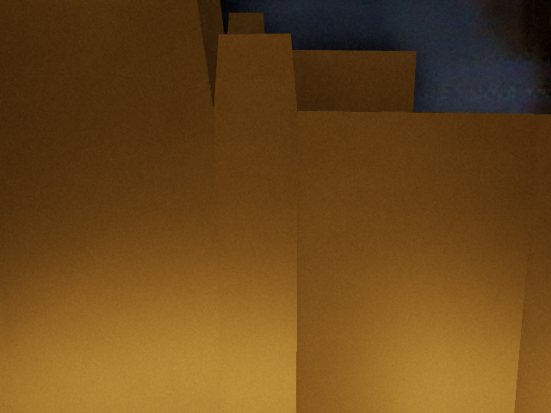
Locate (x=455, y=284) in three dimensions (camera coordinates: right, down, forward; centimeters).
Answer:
(2.2, 0.9, 9.1)

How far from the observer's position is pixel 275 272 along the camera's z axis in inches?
3.72

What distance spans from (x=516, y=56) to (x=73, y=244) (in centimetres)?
14.8

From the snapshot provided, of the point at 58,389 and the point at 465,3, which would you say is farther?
the point at 465,3

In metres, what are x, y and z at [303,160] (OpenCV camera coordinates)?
(0.003, -0.006, 0.091)

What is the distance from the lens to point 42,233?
0.290ft

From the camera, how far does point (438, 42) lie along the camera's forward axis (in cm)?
19.8

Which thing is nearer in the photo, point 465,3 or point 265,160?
point 265,160

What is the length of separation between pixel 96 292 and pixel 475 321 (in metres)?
0.047

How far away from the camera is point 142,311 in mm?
93

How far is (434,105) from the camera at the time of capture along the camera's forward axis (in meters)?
0.202

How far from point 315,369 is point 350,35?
0.120 meters

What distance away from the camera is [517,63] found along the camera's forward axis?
20.0 cm

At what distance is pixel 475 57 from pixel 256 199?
0.127 m

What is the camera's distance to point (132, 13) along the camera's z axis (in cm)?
8.4

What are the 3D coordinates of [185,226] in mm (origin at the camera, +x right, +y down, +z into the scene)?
(-11, 3, 92)

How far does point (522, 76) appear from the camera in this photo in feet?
0.660

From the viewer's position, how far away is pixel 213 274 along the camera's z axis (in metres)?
0.094
